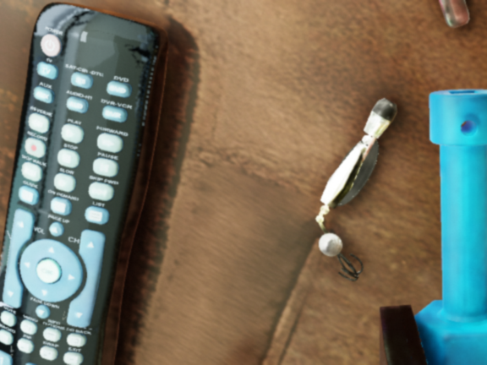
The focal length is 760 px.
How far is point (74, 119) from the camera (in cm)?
27.6
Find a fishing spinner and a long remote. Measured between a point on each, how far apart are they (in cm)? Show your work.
Fishing spinner: pixel (383, 110), depth ≈ 27.5 cm
Long remote: pixel (81, 105), depth ≈ 27.3 cm
Gap in the image plane ≈ 10.9 cm
Depth gap = 27.5 - 27.3 = 0.2 cm
Straight-line distance = √(gap in the image plane² + depth gap²) = √(10.9² + 0.2²) = 10.9 cm
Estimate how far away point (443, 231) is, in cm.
15.8
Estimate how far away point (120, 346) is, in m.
0.33
